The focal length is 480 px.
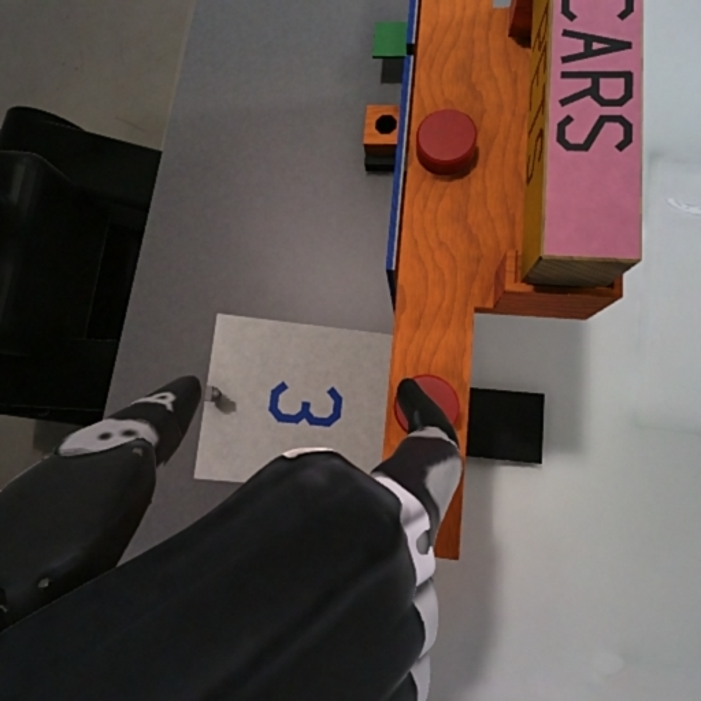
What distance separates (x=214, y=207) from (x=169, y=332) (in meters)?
0.111

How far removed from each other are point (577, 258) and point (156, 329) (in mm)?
335

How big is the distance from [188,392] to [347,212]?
26.3 cm

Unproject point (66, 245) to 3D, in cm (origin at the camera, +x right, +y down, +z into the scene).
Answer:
(-36.5, -13.5, 61.2)

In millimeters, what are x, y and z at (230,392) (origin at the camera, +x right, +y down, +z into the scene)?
(-74, 26, 296)

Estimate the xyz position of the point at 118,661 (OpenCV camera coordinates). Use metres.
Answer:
(-0.029, 0.039, 0.060)

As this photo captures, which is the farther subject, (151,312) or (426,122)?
(151,312)

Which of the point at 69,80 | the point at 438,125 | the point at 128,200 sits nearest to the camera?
the point at 438,125

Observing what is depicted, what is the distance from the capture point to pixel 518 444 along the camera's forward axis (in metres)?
0.327

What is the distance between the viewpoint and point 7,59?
141.0 centimetres

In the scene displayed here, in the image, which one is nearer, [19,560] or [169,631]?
[169,631]

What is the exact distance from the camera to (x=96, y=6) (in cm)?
139.9

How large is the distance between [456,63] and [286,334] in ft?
0.572

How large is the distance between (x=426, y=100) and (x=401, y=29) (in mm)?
223

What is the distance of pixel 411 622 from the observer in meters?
0.095

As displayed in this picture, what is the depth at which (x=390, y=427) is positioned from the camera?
184 mm

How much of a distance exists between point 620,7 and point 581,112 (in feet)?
0.124

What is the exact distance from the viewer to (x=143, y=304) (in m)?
0.393

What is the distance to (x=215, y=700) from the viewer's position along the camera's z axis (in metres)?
0.062

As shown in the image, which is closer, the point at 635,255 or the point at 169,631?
the point at 169,631

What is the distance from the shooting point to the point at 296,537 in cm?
7.8

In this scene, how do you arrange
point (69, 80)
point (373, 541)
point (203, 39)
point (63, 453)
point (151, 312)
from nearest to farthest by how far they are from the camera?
1. point (373, 541)
2. point (63, 453)
3. point (151, 312)
4. point (203, 39)
5. point (69, 80)

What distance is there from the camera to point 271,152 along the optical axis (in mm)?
400
